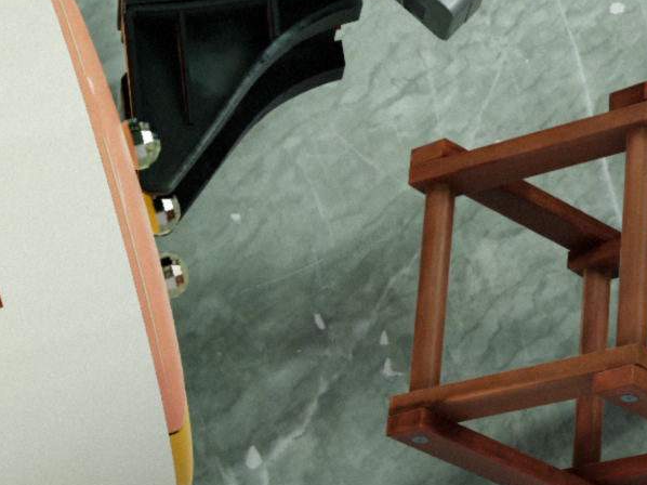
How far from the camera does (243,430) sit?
1299mm

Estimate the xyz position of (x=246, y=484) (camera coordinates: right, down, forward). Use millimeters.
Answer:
(-36, 113, 1289)

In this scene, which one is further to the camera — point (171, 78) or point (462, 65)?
point (462, 65)

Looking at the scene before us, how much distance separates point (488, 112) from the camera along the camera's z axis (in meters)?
1.369

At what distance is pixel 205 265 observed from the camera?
1332 millimetres

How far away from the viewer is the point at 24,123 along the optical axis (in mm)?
1077

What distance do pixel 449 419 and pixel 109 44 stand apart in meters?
0.337

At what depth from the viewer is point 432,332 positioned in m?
1.147

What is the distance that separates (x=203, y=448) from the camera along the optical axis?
1295 millimetres

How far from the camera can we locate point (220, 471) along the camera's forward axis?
50.82 inches

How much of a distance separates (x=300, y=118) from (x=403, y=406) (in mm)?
268

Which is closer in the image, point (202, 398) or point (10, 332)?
point (10, 332)

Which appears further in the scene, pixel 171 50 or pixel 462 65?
pixel 462 65

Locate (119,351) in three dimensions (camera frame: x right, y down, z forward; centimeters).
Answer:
(-8.0, 4.2, 108.1)

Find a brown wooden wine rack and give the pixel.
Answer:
(599,484)

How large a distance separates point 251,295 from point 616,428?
0.607 ft

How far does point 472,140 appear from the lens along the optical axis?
4.471 feet

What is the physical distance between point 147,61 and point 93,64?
82 mm
